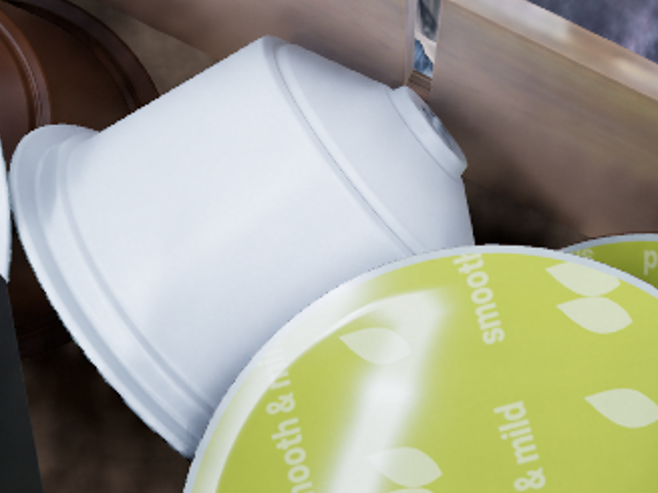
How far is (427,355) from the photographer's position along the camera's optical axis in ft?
0.297

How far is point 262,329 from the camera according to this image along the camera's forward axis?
10.1cm

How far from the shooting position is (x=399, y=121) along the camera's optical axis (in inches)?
4.27

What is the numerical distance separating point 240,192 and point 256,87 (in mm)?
11

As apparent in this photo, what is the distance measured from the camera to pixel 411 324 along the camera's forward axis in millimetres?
92

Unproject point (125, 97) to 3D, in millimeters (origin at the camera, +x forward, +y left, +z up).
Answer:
(150, 28, 20)

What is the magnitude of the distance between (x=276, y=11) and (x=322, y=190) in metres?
0.026

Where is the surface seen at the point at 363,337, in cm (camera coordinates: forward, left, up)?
(9.2, -0.3, -0.8)

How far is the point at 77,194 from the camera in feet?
0.353

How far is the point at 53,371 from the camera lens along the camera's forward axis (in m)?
0.151

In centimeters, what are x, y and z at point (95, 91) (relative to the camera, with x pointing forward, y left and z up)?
(14.0, 3.0, 2.0)

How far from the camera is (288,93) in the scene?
0.338ft

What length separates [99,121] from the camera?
0.138 metres

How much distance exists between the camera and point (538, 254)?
0.092 metres
